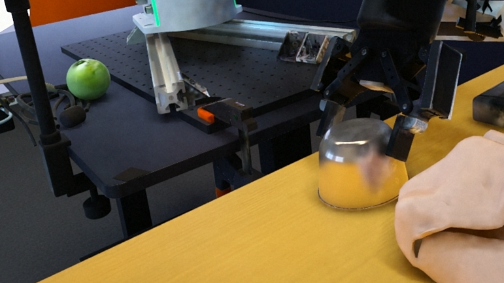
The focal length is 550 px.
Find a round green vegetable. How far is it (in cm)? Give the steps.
Location: (86, 78)
Endpoints: (66, 79), (110, 79)
Span in pixels = 110 - 66 = 44 px
True span ≈ 6.2 cm
Depth = focal length · true span / span in pixels = 550 · 6.2 / 44 = 77.5 cm
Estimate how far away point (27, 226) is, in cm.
192.5
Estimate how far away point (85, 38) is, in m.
1.258
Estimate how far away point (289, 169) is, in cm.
56.5
